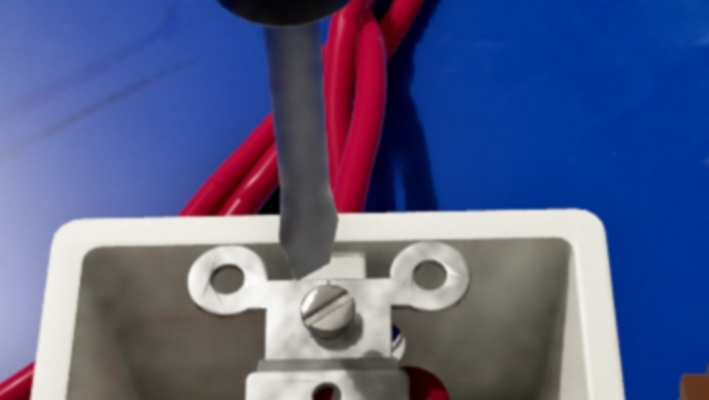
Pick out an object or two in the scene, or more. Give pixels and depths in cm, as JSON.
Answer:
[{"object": "white socket", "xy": [300, 363], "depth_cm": 17.0}]

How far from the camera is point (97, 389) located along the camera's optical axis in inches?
7.23

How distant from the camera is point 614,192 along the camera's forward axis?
0.769ft

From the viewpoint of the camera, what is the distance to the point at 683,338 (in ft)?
0.721

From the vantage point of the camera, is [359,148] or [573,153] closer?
[359,148]

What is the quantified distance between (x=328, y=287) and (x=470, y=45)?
0.090 meters

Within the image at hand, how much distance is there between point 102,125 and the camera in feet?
0.804

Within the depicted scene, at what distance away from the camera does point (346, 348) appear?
172mm

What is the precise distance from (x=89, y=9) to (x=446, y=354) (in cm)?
10.1

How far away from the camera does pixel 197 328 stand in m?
0.195

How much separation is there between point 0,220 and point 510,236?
0.095m

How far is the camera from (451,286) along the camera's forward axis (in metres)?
0.176

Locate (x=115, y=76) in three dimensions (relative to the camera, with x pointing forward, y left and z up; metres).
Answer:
(0.251, 0.041, 0.021)

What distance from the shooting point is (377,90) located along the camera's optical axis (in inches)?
8.79

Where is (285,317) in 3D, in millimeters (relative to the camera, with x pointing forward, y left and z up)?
(174, 8, -14)

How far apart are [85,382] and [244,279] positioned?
2.3 cm
